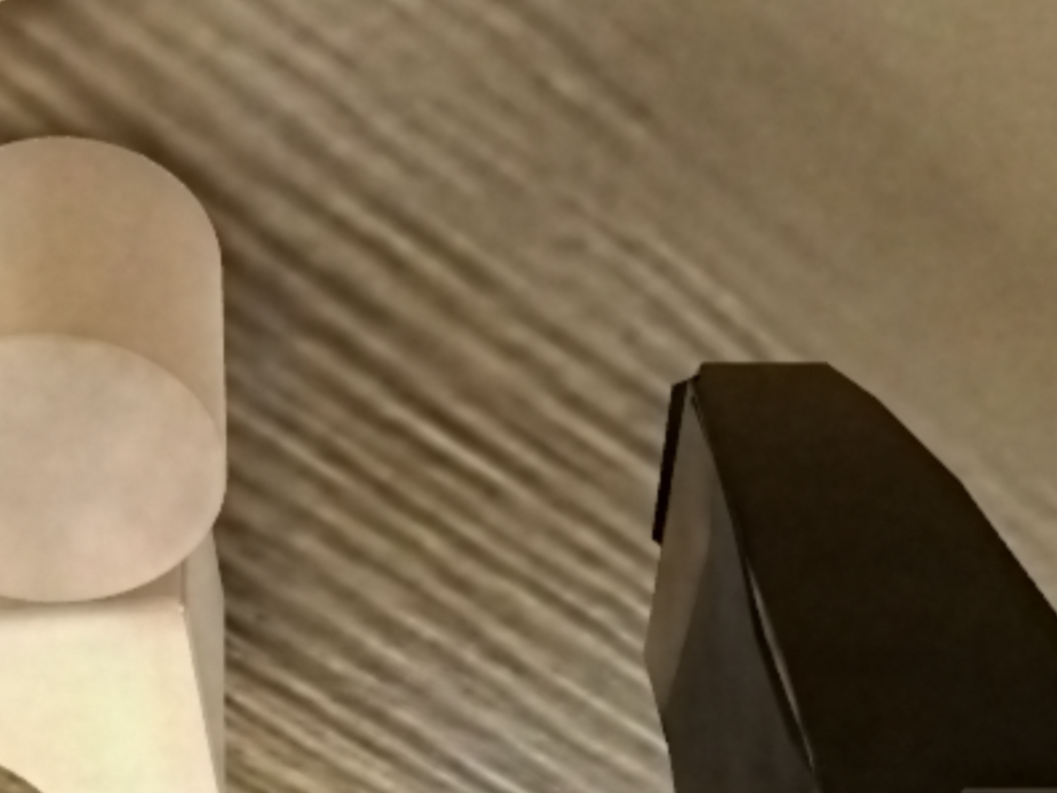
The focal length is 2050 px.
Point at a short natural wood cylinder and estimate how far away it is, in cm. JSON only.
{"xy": [107, 363], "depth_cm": 16.0}
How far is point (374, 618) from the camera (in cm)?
21.8
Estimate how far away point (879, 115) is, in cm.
18.3
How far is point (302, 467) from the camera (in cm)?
20.6
